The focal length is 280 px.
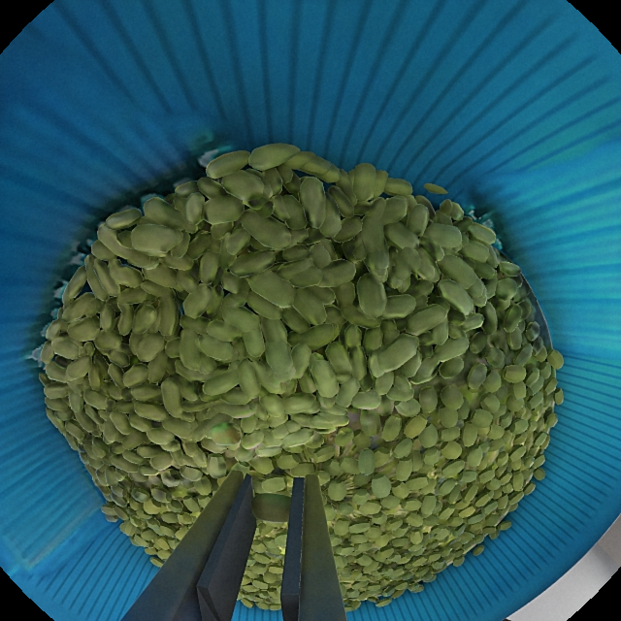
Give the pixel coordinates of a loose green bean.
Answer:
(278, 513)

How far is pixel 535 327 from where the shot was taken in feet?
0.39

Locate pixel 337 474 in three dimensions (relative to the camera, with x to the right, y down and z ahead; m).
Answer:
(0.015, 0.090, 0.134)

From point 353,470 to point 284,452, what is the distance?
0.128ft

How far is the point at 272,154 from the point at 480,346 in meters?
0.13

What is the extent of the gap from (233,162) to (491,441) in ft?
0.66

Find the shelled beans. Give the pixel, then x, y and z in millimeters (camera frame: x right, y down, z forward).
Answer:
(473, 351), at (82, 21, 122)

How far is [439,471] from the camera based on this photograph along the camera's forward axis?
0.14m

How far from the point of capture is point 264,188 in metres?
0.09

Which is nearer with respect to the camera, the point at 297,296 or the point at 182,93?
the point at 182,93

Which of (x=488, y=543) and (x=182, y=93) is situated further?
(x=488, y=543)

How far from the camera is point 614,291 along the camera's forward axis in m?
0.08

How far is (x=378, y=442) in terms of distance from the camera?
134mm

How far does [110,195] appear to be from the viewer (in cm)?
7.6

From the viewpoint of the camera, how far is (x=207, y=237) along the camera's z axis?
10.4cm

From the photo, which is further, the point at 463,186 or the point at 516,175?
the point at 463,186

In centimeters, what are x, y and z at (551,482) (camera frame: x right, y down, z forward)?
(18.7, 13.4, 12.6)

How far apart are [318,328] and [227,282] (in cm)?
4.3

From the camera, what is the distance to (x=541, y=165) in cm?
6.5
